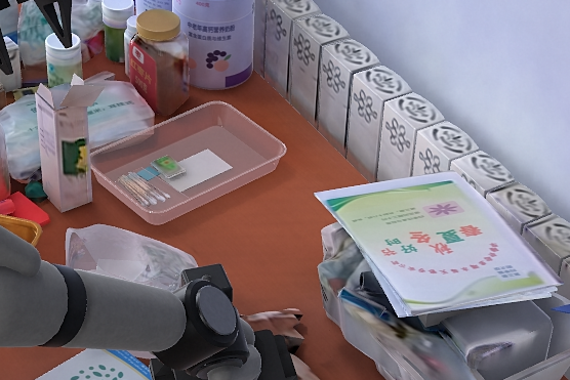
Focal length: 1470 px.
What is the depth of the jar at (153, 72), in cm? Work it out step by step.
Real span ≈ 8.6 cm
Opposite edges: (130, 72), (188, 72)
Span in the image = 188 - 130 = 58 px
Depth = focal length * real span / span in the image = 1470 * 8.6 / 58 = 218.0 cm
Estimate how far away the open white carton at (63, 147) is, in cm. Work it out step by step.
Real span ≈ 18.1 cm
Opposite edges: (56, 207), (71, 82)
Span in the image = sqrt((71 - 56)^2 + (207 - 82)^2) = 126 px
Depth = focal length * real span / span in the image = 1470 * 18.1 / 126 = 211.2 cm
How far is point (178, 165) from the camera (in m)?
2.129
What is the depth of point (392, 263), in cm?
177.7
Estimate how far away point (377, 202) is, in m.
1.900
